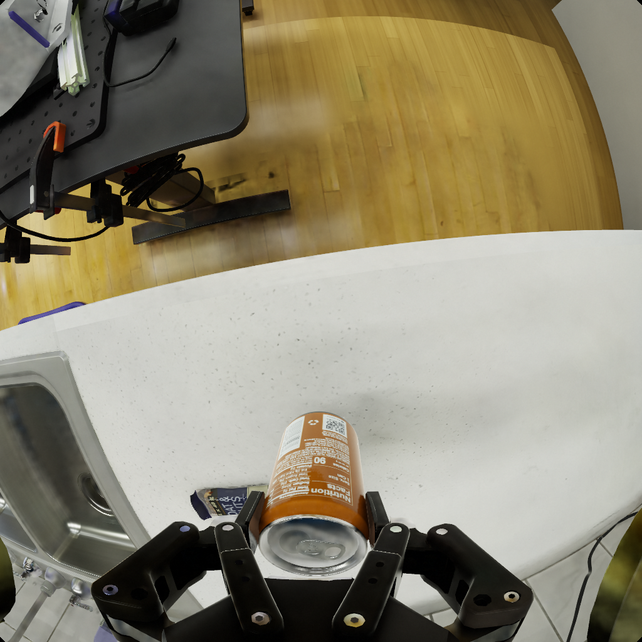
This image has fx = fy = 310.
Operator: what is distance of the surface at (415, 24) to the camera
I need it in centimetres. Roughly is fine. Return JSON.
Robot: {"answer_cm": 90}
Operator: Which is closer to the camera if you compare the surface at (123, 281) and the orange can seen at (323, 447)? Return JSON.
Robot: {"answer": "orange can seen at (323, 447)"}
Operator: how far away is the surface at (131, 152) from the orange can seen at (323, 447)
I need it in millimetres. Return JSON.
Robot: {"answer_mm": 301}
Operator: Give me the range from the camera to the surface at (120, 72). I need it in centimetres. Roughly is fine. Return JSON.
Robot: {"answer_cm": 21}
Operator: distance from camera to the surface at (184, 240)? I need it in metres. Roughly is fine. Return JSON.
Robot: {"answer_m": 1.07}
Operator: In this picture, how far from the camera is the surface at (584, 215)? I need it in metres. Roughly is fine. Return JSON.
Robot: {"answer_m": 1.07}
